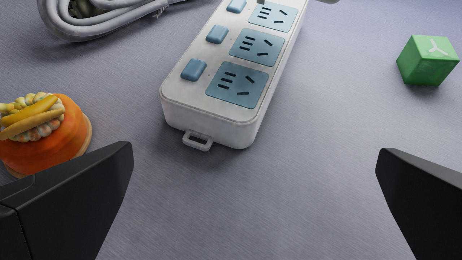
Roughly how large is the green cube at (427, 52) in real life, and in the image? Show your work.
Actual span ~ 4.0 cm
Edges: (426, 85), (429, 35)
Span in the image = sqrt((429 - 426)**2 + (85 - 35)**2) = 50 px
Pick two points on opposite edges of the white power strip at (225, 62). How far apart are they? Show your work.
Actual span ~ 7.1 cm
Edges: (188, 47), (277, 84)
Span in the image = sqrt((277 - 188)**2 + (84 - 47)**2) = 96 px
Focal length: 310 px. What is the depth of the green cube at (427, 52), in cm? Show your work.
Distance from the camera = focal length * actual span / span in the image = 310 * 4.0 / 50 = 24.8 cm
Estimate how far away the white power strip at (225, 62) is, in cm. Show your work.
Distance from the camera = focal length * actual span / span in the image = 310 * 7.1 / 96 = 22.9 cm
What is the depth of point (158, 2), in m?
0.279
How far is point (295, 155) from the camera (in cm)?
21.4
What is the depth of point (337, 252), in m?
0.177
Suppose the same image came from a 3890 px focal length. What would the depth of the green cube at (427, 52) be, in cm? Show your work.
Distance from the camera = focal length * actual span / span in the image = 3890 * 4.0 / 50 = 311.2 cm
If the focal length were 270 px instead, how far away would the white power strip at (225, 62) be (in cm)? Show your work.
Distance from the camera = focal length * actual span / span in the image = 270 * 7.1 / 96 = 20.0 cm
